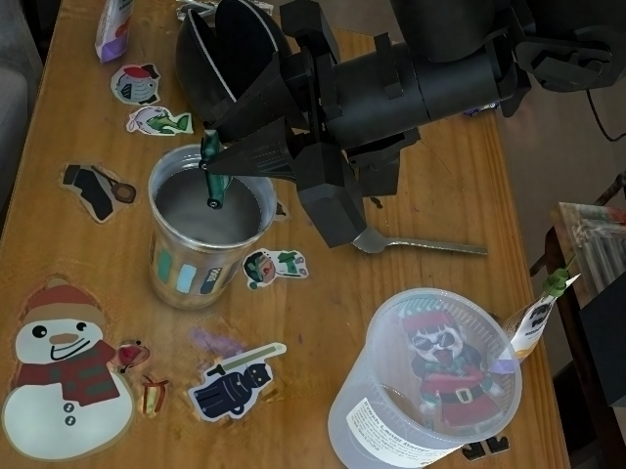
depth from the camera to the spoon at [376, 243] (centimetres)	76.6
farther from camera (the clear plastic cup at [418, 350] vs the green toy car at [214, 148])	clear plastic cup
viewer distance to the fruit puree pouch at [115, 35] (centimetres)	77.9
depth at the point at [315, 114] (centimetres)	51.4
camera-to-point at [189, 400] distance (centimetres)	62.2
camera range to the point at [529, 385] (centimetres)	72.6
